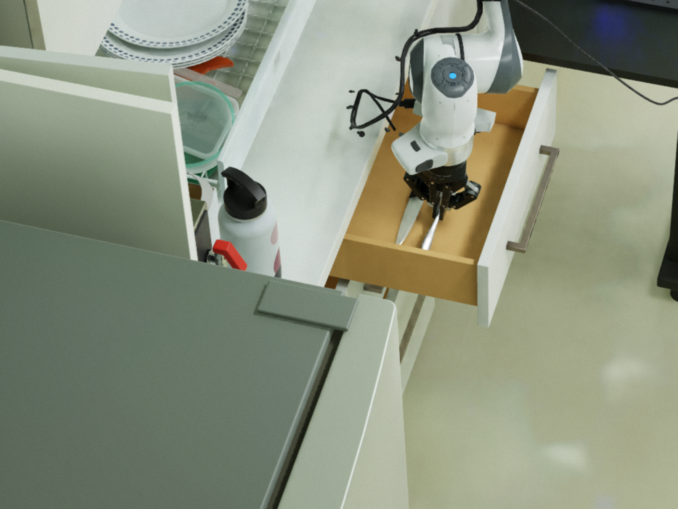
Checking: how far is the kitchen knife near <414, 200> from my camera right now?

4.50 m

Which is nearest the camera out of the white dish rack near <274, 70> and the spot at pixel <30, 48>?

the spot at pixel <30, 48>

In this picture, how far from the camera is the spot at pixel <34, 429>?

2.94 m

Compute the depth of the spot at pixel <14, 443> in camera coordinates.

2.93 m

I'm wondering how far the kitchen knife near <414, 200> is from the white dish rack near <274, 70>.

0.34 m

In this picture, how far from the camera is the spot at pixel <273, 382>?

2.97 m

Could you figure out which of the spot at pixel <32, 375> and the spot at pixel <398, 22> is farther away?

the spot at pixel <398, 22>

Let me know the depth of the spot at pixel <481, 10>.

4.25 m

